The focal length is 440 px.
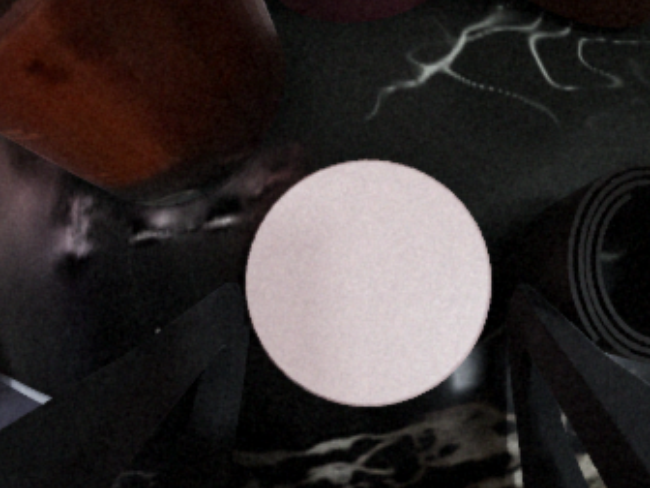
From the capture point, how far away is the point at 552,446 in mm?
74

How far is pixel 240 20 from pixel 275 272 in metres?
0.054

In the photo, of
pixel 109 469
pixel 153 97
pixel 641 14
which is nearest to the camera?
pixel 109 469

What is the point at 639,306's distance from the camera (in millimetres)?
88

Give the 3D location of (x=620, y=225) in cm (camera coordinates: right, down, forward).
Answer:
(7.6, -0.5, 9.6)

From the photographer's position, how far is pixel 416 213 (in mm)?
87

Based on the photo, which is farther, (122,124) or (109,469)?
(122,124)

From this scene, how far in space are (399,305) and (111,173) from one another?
0.232 ft

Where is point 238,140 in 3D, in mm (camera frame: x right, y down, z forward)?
(-22, -26, 109)

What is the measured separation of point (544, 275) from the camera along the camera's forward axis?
81 millimetres

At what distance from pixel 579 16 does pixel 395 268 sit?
0.101 metres

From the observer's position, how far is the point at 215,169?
0.111 m

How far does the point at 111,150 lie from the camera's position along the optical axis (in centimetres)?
8.4

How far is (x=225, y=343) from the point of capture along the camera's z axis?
0.306 feet

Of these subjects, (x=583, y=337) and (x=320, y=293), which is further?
(x=320, y=293)

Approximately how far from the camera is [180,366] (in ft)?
0.243

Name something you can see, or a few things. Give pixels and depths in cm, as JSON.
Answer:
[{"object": "pink round container", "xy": [389, 266], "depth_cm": 8.6}]

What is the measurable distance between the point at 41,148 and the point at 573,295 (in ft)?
0.351
